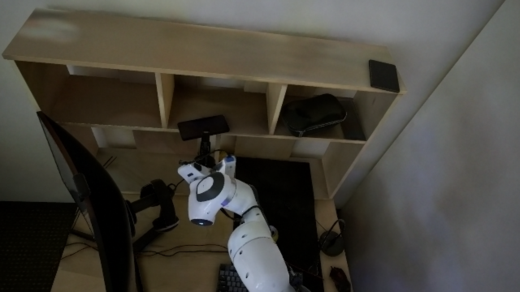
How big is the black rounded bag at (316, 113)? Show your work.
Actual size ≈ 24.2 cm
Edge pixels: (283, 122), (343, 106)
Apparent size = √((343 - 283)² + (122 - 106)²) = 62 px
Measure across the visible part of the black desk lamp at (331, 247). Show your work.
Actual size ≈ 11.7 cm
Edge pixels: (318, 243), (342, 251)
Apparent size = √((342 - 318)² + (251 - 243)²) = 25 px
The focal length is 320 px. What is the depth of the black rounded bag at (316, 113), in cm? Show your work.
Depth = focal length × actual size / apparent size = 320 × 24.2 / 62 = 124.9 cm
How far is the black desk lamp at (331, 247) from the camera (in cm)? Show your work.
Depth = focal length × actual size / apparent size = 320 × 11.7 / 25 = 149.8 cm
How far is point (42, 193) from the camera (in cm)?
200.9
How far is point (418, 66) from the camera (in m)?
1.364
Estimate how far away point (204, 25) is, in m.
1.161
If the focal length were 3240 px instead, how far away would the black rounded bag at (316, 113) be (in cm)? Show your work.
Depth = focal length × actual size / apparent size = 3240 × 24.2 / 62 = 1264.6 cm
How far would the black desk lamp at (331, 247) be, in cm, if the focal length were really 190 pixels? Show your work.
Depth = focal length × actual size / apparent size = 190 × 11.7 / 25 = 88.9 cm
